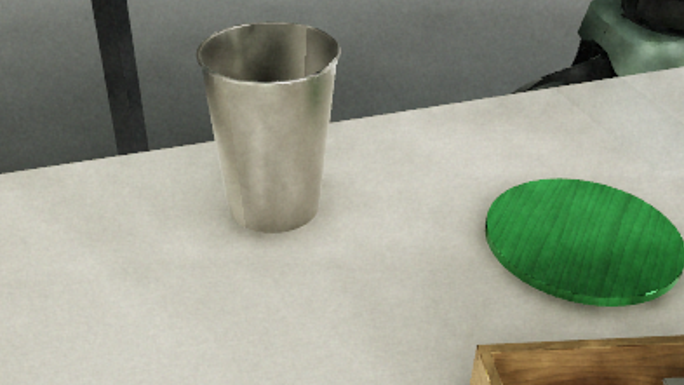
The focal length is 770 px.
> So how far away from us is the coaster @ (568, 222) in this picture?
35.8cm.
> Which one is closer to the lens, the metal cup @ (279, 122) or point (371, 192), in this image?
The metal cup @ (279, 122).
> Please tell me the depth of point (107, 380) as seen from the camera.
28.1cm.
